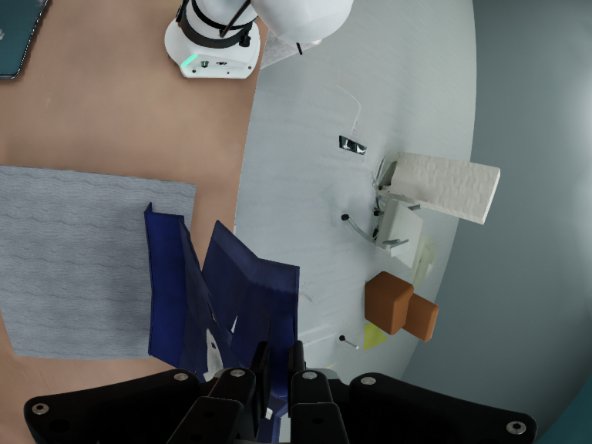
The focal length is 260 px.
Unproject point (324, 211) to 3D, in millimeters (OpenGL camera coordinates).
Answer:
(208, 75, -1876)

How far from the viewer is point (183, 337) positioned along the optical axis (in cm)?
43.6

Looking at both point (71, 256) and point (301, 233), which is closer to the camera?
point (71, 256)

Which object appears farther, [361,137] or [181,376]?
[361,137]

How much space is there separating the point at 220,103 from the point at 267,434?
0.626 m

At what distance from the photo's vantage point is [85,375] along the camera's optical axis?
479mm

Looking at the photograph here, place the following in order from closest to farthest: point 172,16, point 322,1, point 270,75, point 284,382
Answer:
point 284,382 → point 322,1 → point 172,16 → point 270,75

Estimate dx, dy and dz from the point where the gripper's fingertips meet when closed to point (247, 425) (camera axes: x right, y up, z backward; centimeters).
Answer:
(-0.6, 1.2, 6.2)

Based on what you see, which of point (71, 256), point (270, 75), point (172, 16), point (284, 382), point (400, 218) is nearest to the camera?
point (284, 382)

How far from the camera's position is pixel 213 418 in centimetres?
4.4

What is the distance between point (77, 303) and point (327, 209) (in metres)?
1.661

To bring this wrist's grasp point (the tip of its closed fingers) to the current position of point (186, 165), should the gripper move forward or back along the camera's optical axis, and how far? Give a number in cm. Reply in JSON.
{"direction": "forward", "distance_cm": 42.4}

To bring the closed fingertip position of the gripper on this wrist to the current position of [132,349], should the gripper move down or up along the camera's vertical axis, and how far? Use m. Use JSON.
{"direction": "down", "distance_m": 0.236}

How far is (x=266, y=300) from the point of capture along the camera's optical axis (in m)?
0.133

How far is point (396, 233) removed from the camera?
1.723 meters

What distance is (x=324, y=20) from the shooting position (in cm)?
20.9

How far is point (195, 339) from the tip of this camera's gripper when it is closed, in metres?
0.331

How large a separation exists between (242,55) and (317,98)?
124.8 centimetres

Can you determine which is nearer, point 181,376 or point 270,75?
point 181,376

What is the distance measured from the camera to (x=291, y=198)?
1678 mm

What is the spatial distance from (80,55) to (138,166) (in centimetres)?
29.0

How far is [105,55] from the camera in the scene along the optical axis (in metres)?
0.360

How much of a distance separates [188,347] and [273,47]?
101.9cm

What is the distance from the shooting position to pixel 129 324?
0.472 m

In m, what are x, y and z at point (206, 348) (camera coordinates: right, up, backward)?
(-0.130, -0.184, -0.336)

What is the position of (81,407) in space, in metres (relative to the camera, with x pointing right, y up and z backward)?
(-0.055, -0.048, -0.039)

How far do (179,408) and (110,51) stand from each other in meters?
0.618
